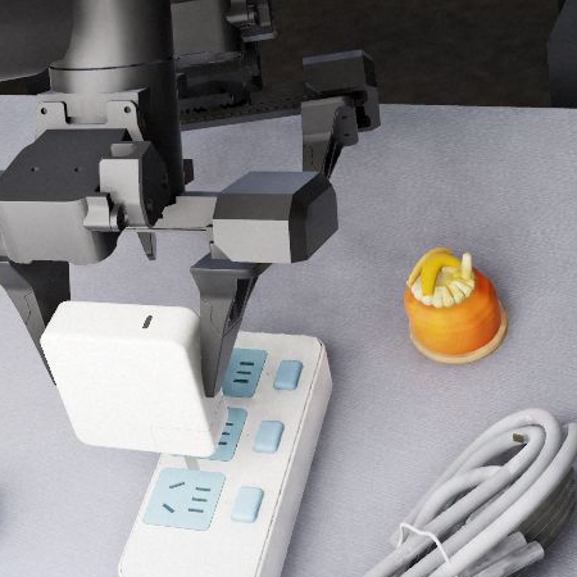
- estimated width of the orange toy (millimeters): 52
